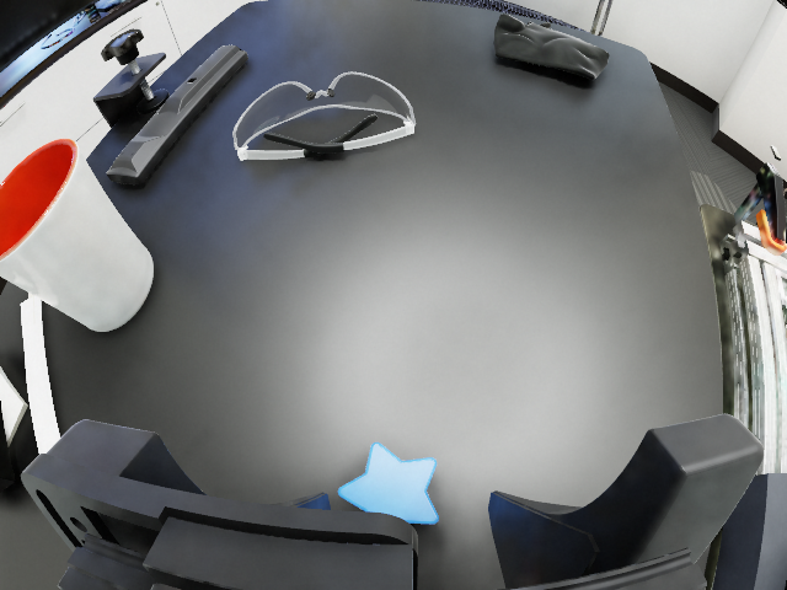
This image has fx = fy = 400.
Centering the tool tip on the blue block near (x=401, y=486) calls for a sideways translation of 0.003 m to the left.
To be level with the black clamp near (x=114, y=90), the gripper must still advance 0.237 m.
The distance from the fingertips to the white mug near (x=105, y=274) is 0.208 m.
